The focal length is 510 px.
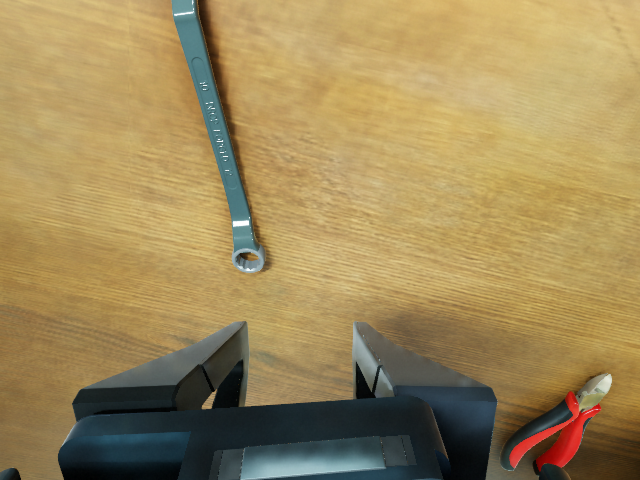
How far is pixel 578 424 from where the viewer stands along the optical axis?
342 millimetres

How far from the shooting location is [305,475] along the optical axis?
0.270 feet

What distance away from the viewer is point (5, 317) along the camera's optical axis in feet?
1.053

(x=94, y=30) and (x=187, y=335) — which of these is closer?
(x=94, y=30)

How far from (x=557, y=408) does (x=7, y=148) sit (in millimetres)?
367

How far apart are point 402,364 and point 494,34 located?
0.160 m

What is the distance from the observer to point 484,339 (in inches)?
12.52

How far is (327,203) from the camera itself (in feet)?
0.870

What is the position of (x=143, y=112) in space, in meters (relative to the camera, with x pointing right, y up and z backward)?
(-0.083, 0.060, -0.240)

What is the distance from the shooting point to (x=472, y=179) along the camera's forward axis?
0.254 metres

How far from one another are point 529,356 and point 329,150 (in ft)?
0.629

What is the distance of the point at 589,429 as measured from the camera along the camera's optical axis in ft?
1.201

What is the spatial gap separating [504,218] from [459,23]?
0.103 m

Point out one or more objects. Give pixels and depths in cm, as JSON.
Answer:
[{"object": "red handled cutting pliers", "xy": [565, 413], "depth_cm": 33.8}]

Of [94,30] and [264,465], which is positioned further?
[94,30]

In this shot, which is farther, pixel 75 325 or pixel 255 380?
pixel 255 380

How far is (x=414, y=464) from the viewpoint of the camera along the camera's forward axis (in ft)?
0.273

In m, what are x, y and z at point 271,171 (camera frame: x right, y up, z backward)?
(-0.024, 0.034, -0.256)
